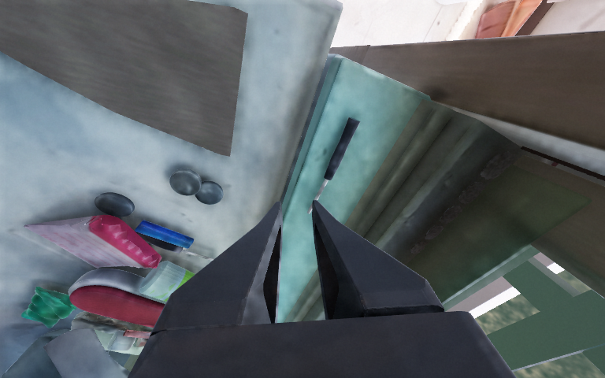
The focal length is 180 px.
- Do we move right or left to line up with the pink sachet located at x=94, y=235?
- Left
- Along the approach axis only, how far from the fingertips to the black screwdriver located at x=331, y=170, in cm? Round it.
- 2 cm
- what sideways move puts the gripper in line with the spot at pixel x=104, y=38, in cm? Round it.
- Left: 8 cm
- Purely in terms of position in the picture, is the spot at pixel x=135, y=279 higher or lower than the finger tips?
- Lower
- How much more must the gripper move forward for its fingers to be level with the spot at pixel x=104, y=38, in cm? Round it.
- 2 cm
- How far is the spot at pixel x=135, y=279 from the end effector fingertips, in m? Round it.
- 0.18 m
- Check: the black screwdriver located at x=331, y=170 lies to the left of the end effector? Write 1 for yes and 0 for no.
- 0
